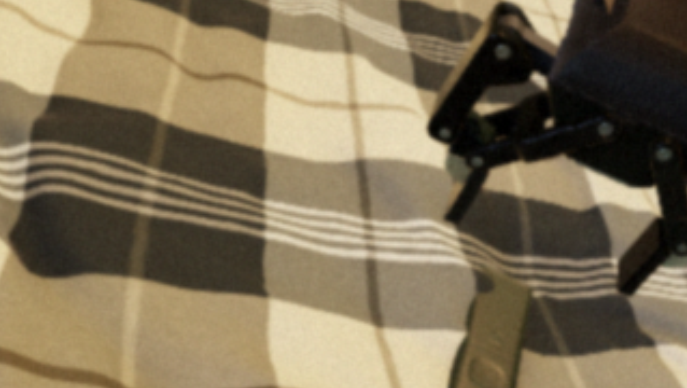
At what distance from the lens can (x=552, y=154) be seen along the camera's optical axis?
0.930ft

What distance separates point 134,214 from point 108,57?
15.9 centimetres

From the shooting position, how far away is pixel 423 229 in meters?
0.55

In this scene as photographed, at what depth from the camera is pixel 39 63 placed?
0.56 m

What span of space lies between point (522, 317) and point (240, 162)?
0.786 ft

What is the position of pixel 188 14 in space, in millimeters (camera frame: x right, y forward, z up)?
(-135, 675, 161)

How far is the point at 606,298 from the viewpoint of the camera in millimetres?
561

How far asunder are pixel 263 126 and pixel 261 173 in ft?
0.20

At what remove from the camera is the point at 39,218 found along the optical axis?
0.46 metres

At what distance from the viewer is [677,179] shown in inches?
10.77

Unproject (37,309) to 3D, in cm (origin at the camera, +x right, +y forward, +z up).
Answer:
(-15.8, 39.9, -6.1)

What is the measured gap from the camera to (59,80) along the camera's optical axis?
21.54 inches

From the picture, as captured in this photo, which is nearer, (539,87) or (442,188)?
(442,188)

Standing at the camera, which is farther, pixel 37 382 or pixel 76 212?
pixel 76 212

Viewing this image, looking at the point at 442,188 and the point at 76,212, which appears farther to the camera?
the point at 442,188

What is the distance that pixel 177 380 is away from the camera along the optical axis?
1.318 ft

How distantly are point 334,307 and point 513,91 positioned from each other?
38.0 centimetres
